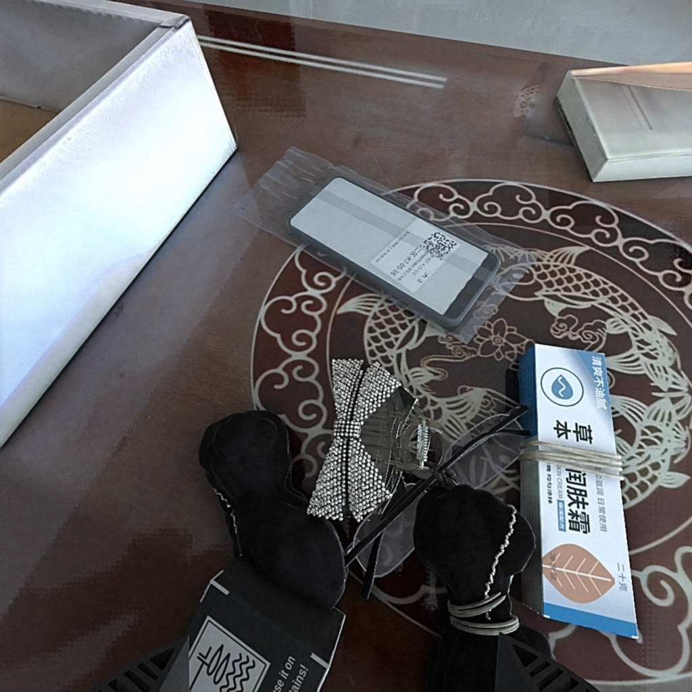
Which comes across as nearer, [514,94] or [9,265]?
[9,265]

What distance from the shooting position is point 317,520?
178 mm

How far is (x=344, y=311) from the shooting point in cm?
26.9

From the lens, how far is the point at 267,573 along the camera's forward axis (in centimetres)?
16.3

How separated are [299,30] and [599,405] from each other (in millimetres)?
543

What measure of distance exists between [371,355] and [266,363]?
0.08 meters

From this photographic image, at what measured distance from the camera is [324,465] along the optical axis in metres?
0.18

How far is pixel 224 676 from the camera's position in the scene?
0.455 feet

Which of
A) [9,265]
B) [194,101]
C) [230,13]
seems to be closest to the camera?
[9,265]

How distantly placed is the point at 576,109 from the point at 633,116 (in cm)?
4.7

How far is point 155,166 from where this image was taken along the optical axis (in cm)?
27.4

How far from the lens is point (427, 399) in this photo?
0.24 m

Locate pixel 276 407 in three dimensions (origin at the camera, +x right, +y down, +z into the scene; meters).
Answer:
(-0.048, 0.043, 0.240)

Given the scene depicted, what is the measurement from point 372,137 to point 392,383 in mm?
284

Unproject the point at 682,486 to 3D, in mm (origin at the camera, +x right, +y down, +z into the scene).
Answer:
(203, 84, 208)

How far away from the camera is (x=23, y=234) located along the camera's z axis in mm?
207

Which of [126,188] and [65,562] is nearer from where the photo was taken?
[65,562]

